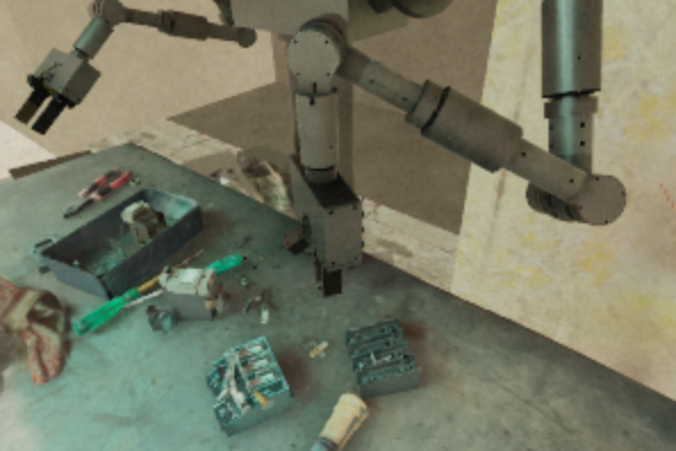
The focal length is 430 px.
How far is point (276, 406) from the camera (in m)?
0.49
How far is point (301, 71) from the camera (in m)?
0.44
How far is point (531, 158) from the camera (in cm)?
47.2
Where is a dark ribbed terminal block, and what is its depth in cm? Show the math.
Location: (383, 379)
Endpoints: (373, 323), (393, 393)
Size in pixels = √((393 − 373)² + (393 − 323)²) = 73 px
Physical size ≈ 9.1 cm
Depth = focal length × physical size / size in pixels = 430 × 9.1 / 73 = 53.6 cm
